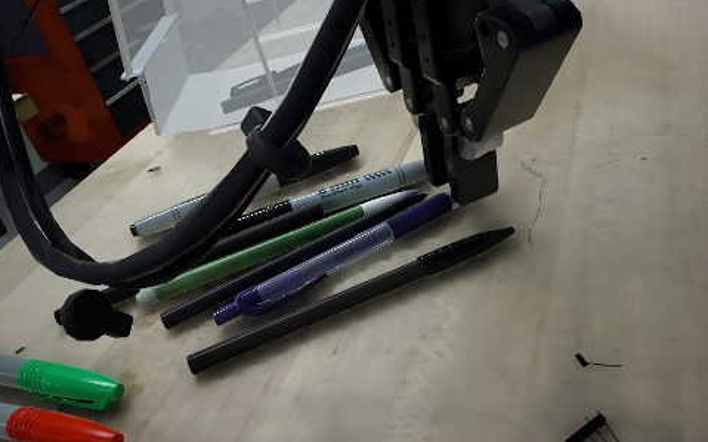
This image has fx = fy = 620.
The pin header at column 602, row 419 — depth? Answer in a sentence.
The pin header at column 602, row 419 has a depth from the camera of 19.4 centimeters.
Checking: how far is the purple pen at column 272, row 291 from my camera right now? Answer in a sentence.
The estimated depth of the purple pen at column 272, row 291 from the camera is 27.3 centimeters.
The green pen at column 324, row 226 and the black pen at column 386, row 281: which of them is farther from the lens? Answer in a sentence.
Of the green pen at column 324, row 226 and the black pen at column 386, row 281, the one sitting further away is the green pen.
